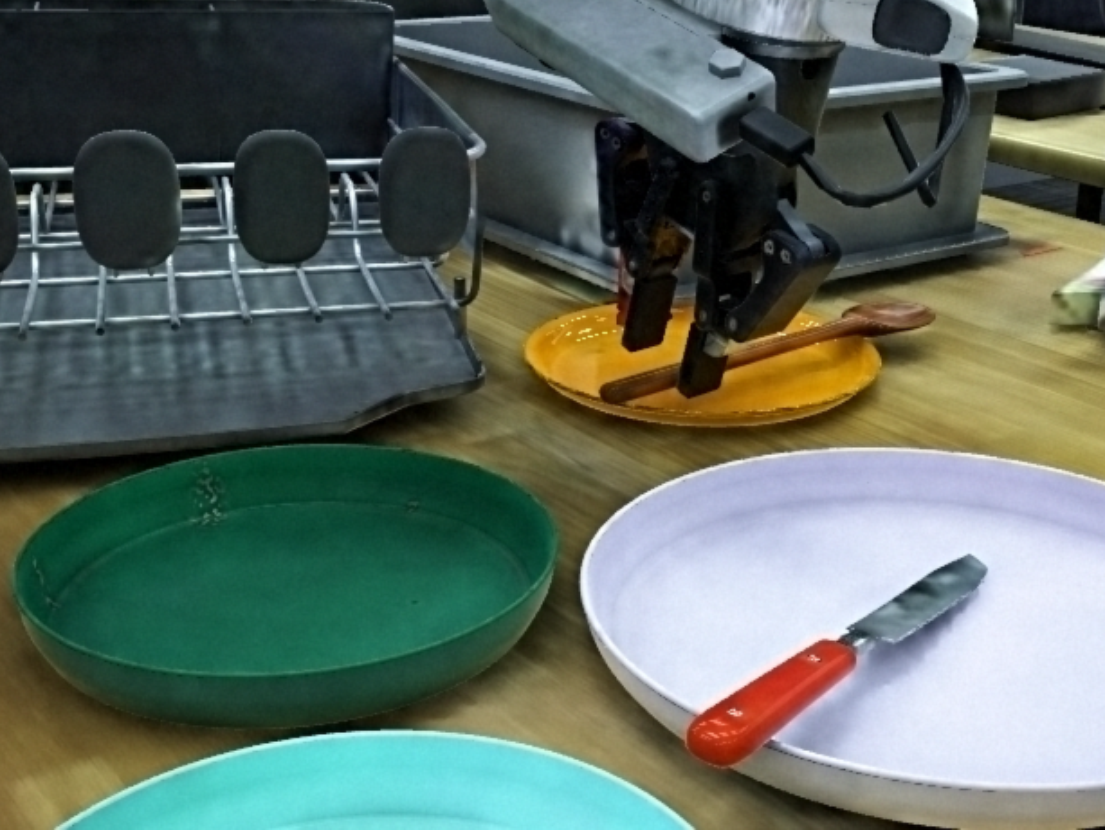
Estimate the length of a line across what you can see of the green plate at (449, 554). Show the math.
Real span ~ 18.2 cm
Edges: (18, 608), (555, 564)
Span in pixels = sqrt((555 - 18)**2 + (608 - 564)**2) = 539 px
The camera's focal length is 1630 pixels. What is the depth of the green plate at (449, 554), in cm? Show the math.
Distance = focal length * real span / span in pixels = 1630 * 18.2 / 539 = 55.0 cm
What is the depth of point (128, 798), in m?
0.419
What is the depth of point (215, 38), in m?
0.957
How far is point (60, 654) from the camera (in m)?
0.497
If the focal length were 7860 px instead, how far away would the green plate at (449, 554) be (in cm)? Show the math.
Distance = focal length * real span / span in pixels = 7860 * 18.2 / 539 = 265.4 cm
